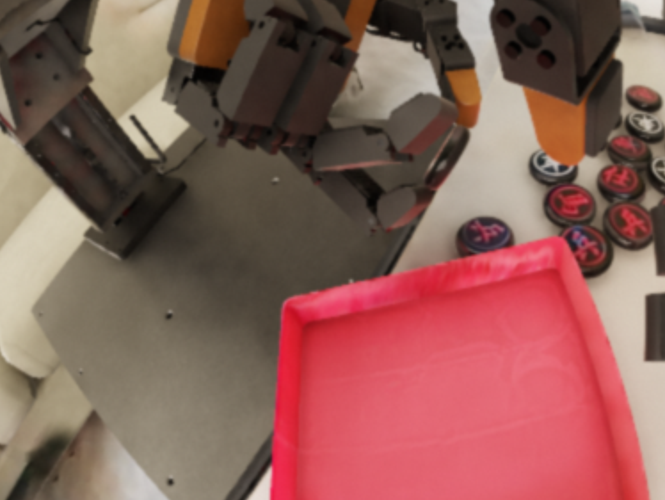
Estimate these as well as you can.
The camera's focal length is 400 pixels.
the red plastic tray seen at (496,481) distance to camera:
6.9 inches
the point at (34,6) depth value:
8.9 inches
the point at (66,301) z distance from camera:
21.9 inches
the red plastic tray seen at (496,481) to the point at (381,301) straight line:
5.6 inches
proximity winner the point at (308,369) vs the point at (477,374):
the point at (477,374)
